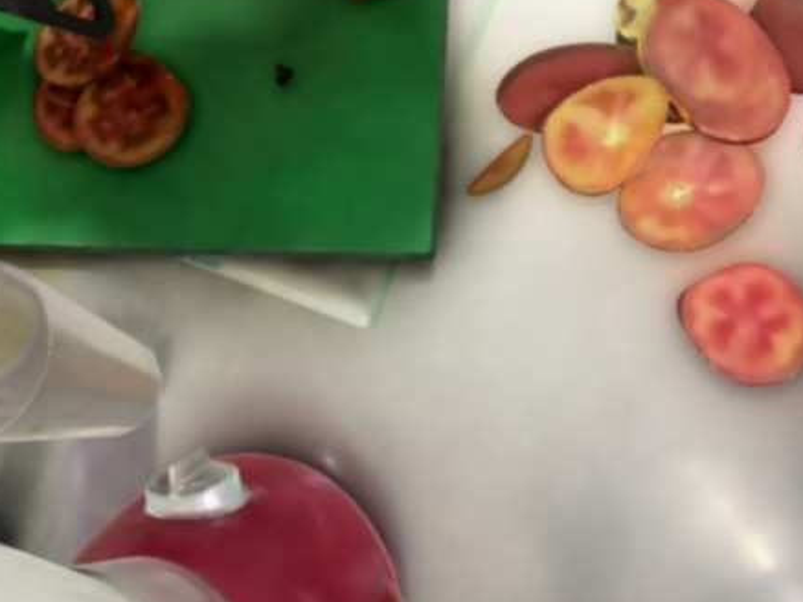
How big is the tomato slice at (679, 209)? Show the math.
Real size ≈ 6.6 cm
Endpoints: (650, 247), (729, 145)
Apparent size = √((729 − 650)² + (247 − 145)²) = 129 px
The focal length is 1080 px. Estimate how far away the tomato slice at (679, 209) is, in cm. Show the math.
Distance = focal length × real size ÷ apparent size = 1080 × 6.6 ÷ 129 = 55.3 cm
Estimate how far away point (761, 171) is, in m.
0.539
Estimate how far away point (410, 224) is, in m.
0.583
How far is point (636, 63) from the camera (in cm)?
57.6
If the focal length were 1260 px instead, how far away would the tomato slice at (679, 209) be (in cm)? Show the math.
Distance = focal length × real size ÷ apparent size = 1260 × 6.6 ÷ 129 = 64.5 cm
